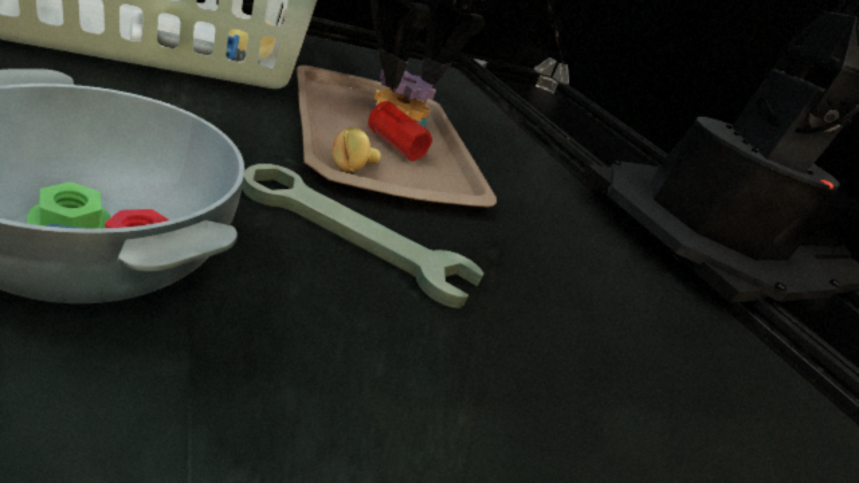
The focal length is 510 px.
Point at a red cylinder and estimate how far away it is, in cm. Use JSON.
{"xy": [396, 132], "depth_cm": 42.0}
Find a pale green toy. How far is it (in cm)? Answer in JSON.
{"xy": [407, 255], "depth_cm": 30.3}
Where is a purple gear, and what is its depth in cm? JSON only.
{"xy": [419, 86], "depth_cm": 47.2}
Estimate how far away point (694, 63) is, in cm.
66.2
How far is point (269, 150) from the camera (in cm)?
37.1
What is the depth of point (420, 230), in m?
0.351
